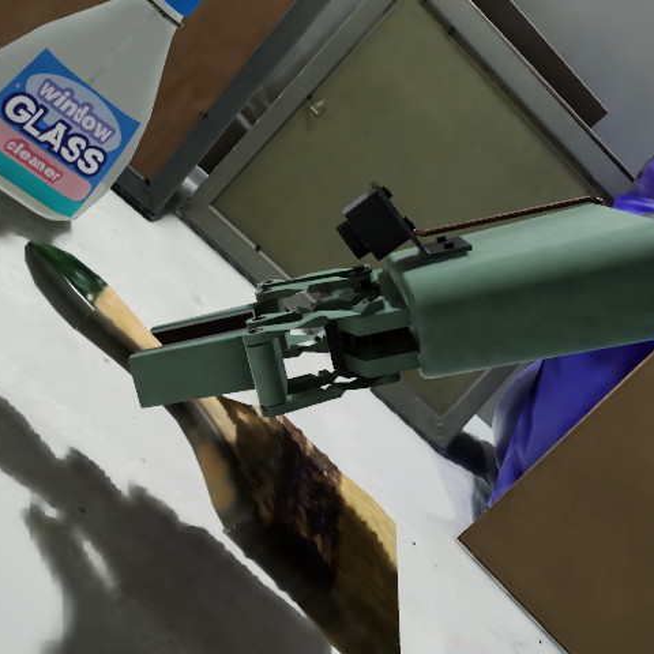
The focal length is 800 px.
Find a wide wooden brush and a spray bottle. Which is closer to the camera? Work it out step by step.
Wide wooden brush: at (294, 538), depth: about 31.8 cm
Spray bottle: at (52, 135), depth: about 47.6 cm
Depths: 31.8 < 47.6
Answer: wide wooden brush
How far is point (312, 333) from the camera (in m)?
0.767
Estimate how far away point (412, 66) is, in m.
0.714
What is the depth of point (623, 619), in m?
0.658
